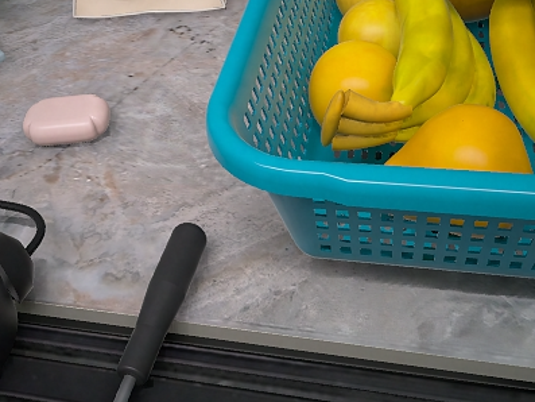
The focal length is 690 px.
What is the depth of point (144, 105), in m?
0.515
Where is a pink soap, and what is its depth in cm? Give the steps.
Pixel: (50, 123)
Opposite edges: (23, 124), (110, 115)
Apparent span = √((110 - 23)² + (124 - 115)²) = 87 px
Actual span ≈ 6.1 cm
Depth = focal length · actual span / apparent span = 690 · 6.1 / 87 = 48.4 cm
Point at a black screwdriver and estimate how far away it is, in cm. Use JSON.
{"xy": [151, 327], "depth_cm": 34.3}
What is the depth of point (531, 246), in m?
0.320
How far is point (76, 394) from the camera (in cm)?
33.7
